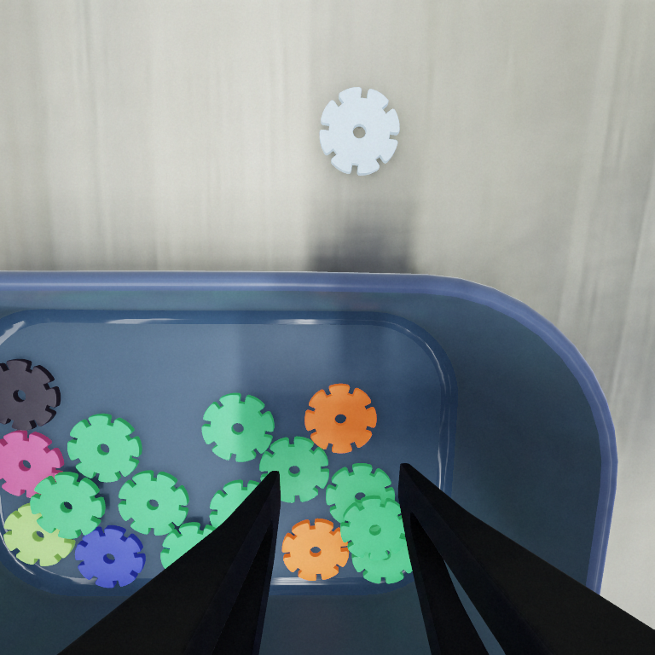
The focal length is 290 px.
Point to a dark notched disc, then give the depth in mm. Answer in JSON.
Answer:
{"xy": [9, 397], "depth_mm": 132}

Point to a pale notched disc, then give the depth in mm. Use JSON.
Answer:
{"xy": [379, 122], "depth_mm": 120}

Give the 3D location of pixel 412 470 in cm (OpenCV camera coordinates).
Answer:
(2.7, 4.6, 9.5)

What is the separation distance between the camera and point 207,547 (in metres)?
0.061

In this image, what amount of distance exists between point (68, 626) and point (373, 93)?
0.878 ft

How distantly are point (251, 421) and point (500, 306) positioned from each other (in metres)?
0.111

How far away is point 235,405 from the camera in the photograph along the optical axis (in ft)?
0.438

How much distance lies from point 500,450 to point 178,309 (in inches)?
5.39

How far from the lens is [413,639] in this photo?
0.128 m

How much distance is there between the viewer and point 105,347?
132 mm

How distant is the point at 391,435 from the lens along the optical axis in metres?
0.139

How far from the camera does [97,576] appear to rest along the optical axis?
0.145 m

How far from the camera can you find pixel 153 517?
0.141m

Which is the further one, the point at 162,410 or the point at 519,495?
the point at 162,410

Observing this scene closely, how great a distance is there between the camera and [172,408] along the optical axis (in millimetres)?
136

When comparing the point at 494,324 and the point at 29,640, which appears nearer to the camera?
the point at 494,324

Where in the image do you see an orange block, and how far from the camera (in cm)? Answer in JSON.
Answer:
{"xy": [355, 408], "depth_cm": 13.4}

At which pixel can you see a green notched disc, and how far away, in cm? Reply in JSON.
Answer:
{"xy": [52, 513], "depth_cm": 13.7}

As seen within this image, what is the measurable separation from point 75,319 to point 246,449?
0.313 ft

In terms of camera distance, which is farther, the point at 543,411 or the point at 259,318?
the point at 259,318

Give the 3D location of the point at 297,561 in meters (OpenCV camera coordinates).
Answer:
(-0.015, 0.115, 0.145)
